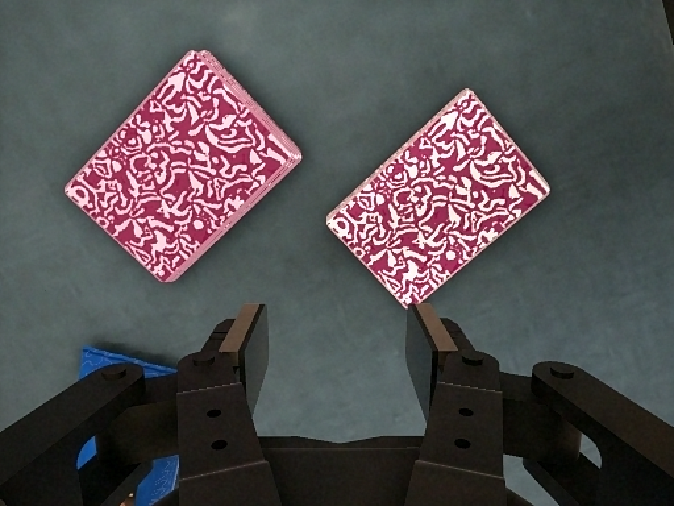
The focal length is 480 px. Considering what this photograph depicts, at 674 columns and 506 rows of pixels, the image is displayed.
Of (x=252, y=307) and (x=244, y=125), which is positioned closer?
(x=252, y=307)

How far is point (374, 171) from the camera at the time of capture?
0.749ft

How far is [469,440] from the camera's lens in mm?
75

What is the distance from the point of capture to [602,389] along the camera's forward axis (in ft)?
0.328

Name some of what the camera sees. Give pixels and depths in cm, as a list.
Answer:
- pink patterned block [421,211]: 23.0 cm

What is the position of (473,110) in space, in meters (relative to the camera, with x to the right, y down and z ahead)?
(0.062, -0.065, 0.219)

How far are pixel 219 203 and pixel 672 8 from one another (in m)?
0.348

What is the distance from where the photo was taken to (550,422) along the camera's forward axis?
0.104 meters

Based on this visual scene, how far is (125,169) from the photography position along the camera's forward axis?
0.220 metres

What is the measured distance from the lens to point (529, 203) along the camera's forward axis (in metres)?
0.229

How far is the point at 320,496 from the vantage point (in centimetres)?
7.2

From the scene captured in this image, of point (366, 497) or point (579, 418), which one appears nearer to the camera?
point (366, 497)

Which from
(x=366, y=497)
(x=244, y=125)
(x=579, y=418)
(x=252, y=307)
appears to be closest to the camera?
(x=366, y=497)

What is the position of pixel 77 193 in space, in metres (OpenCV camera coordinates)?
(-0.121, -0.028, 0.223)

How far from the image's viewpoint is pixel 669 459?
0.079 m

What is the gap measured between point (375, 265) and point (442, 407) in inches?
6.05
